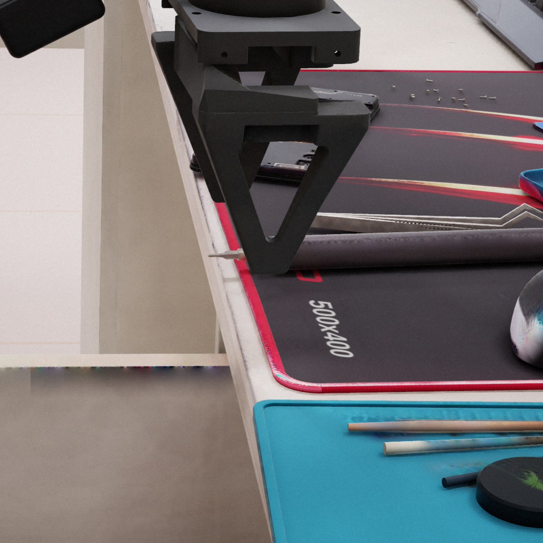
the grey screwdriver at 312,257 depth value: 957 mm
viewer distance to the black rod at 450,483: 754 mm
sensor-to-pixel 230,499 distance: 992 mm
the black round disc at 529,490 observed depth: 739 mm
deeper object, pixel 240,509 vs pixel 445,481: pixel 240,509
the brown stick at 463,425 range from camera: 799 mm
